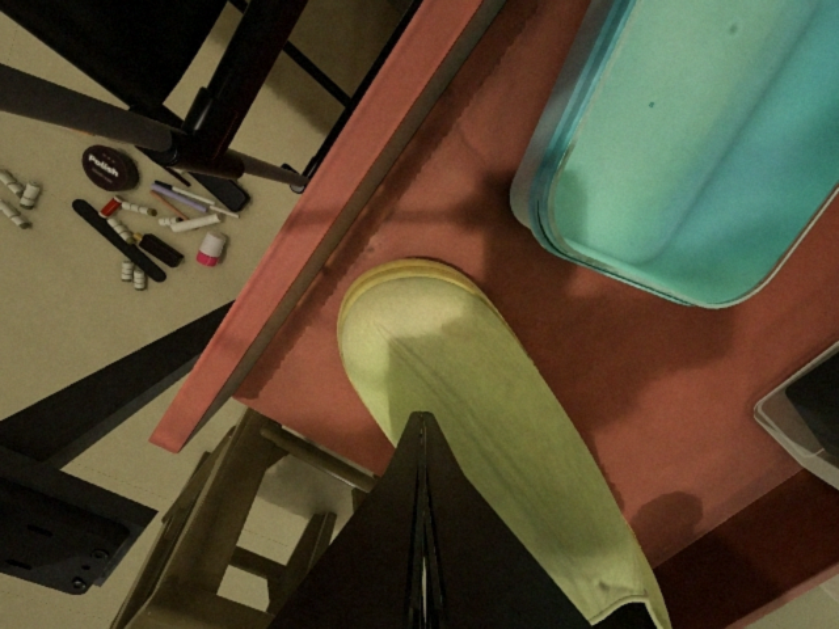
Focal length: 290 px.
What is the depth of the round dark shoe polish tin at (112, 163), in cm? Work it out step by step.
True size ≈ 7.1 cm
Edge pixels: (100, 187), (119, 150)
Size in the image = √((119 - 100)² + (187 - 150)²) = 42 px
Distance = focal length × true size / size in the image = 290 × 7.1 / 42 = 49.0 cm
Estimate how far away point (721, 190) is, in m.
0.15
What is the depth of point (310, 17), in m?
0.44
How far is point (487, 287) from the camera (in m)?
0.18
